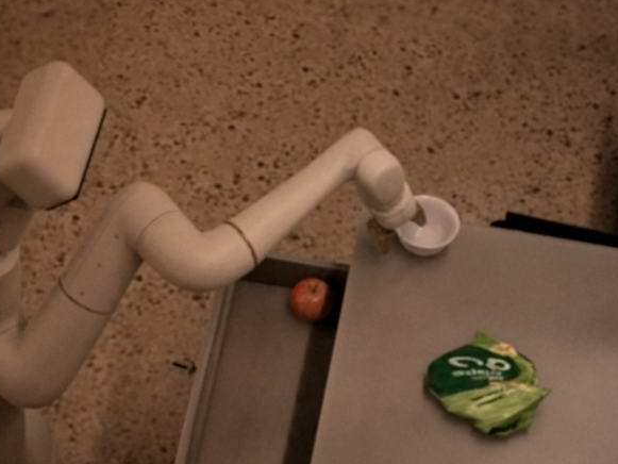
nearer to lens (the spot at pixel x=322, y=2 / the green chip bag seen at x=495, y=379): The green chip bag seen at x=495, y=379
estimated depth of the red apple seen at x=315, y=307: 4.47 m
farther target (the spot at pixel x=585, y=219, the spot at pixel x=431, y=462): The spot at pixel x=585, y=219
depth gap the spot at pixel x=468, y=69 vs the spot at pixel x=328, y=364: 1.27 m
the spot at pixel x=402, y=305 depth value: 4.27 m
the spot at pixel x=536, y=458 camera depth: 4.09 m
